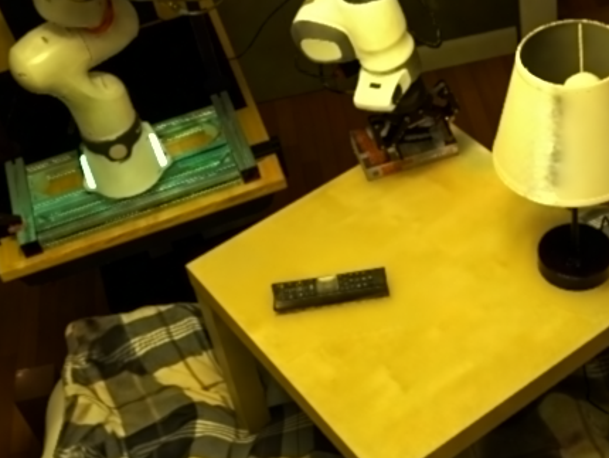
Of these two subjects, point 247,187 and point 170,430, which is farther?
point 247,187

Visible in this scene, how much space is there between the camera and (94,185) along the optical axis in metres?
2.295

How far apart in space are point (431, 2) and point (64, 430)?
209.8cm

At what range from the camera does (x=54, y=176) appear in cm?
242.5

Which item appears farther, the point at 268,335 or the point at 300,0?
the point at 300,0

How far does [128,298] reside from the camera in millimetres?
3194

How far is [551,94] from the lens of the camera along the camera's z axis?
4.660 feet

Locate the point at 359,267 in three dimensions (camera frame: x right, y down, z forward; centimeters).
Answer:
(8.8, 6.2, 180.2)

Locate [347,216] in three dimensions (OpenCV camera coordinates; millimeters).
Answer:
(73, -21, 1887)

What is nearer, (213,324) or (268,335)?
(268,335)

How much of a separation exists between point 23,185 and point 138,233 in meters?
0.286

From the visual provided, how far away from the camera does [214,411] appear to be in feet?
7.064

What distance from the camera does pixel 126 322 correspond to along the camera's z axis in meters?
2.344

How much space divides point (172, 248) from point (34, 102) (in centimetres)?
74.8

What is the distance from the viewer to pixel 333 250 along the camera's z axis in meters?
1.837

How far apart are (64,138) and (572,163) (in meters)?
1.399

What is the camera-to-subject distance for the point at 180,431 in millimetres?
2113
